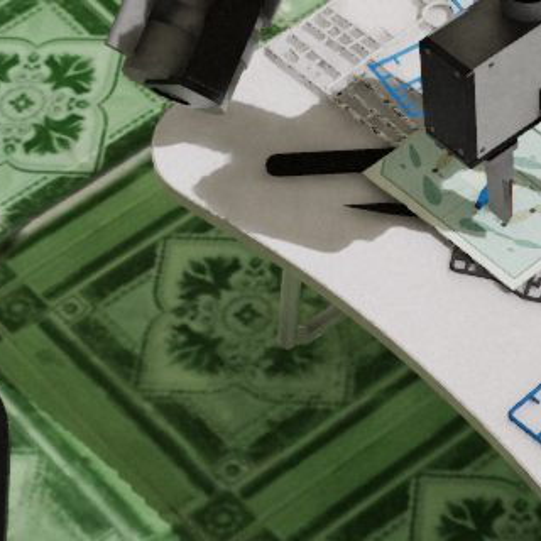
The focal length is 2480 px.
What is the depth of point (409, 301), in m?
1.630
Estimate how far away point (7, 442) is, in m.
1.552
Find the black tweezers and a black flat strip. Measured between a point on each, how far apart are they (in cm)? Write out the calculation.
Black tweezers: at (381, 207), depth ≈ 168.0 cm
Black flat strip: at (276, 163), depth ≈ 171.5 cm
Offset across the image ≈ 7.7 cm
Depth offset = 171.5 - 168.0 = 3.5 cm
Total distance = √(offset across the image² + depth offset²) = √(7.7² + 3.5²) = 8.5 cm
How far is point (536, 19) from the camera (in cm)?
149.4
